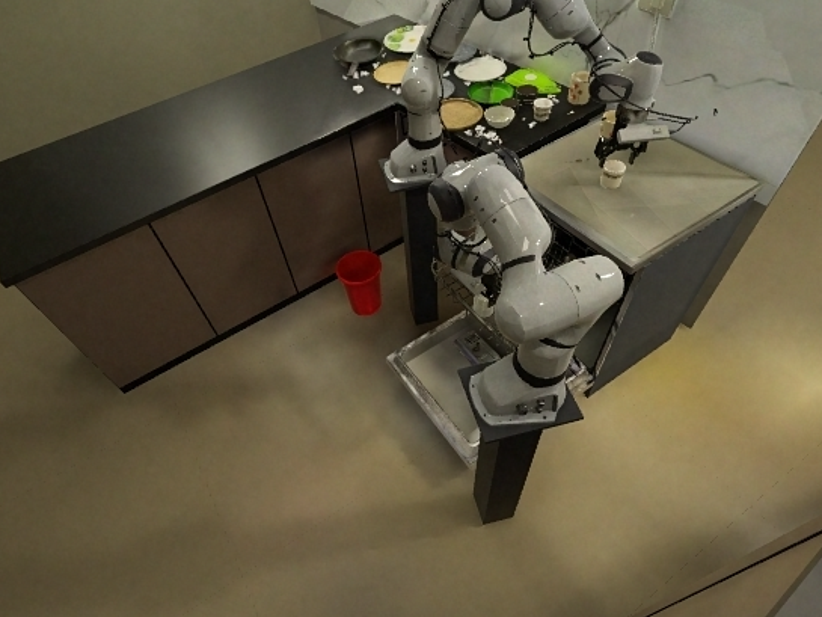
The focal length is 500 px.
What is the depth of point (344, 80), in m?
2.30
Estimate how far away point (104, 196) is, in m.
1.92
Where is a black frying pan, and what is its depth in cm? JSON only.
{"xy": [359, 49], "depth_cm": 247.0}
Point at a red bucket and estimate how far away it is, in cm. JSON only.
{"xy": [365, 276], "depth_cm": 251.5}
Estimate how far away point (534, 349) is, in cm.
100.0
